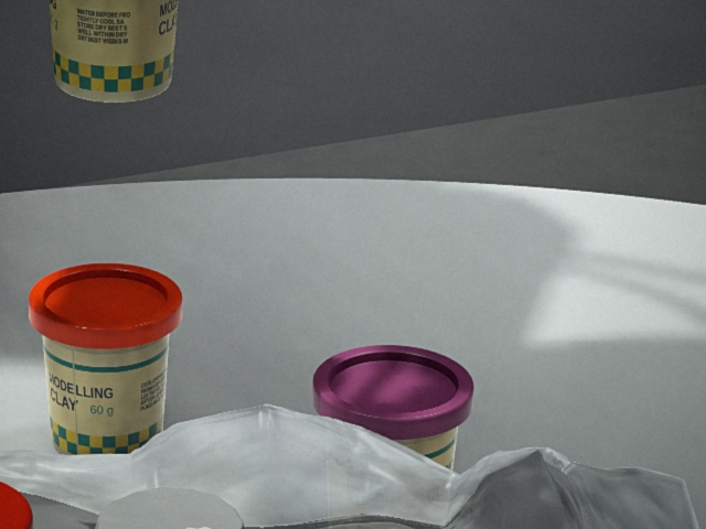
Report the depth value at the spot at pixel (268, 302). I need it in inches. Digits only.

41.9

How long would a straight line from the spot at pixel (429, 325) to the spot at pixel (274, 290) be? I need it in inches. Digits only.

2.5

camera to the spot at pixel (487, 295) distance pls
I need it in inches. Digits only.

42.3

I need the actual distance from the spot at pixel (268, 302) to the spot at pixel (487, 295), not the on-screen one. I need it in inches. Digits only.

3.3

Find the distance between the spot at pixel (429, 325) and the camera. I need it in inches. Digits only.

41.4

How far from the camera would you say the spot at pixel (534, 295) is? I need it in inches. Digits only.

42.4

